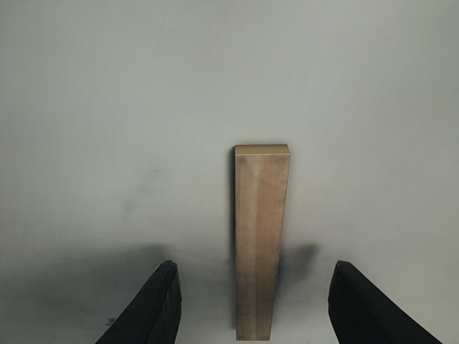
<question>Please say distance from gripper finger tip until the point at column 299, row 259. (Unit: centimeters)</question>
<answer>It measures 2.7 centimetres.</answer>
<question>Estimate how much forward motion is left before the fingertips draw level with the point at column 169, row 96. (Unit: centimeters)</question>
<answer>Still 0.9 centimetres.</answer>
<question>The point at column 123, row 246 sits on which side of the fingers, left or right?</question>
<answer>The point at column 123, row 246? left.</answer>
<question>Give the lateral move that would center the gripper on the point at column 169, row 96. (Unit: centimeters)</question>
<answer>2.7 centimetres left, more or less.</answer>
